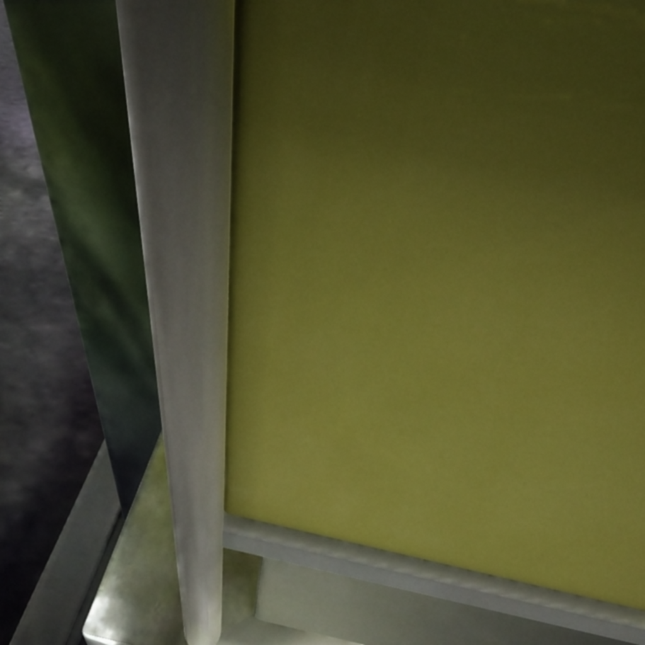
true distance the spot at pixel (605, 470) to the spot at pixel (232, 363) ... 11 cm
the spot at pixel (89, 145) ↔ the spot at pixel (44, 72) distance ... 4 cm
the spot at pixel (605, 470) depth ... 19 cm
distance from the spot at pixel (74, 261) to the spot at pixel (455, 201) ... 28 cm
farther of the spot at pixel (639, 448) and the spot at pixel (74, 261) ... The spot at pixel (74, 261)
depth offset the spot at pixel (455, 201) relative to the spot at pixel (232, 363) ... -5 cm
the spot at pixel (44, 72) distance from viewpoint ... 29 cm
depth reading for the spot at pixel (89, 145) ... 31 cm
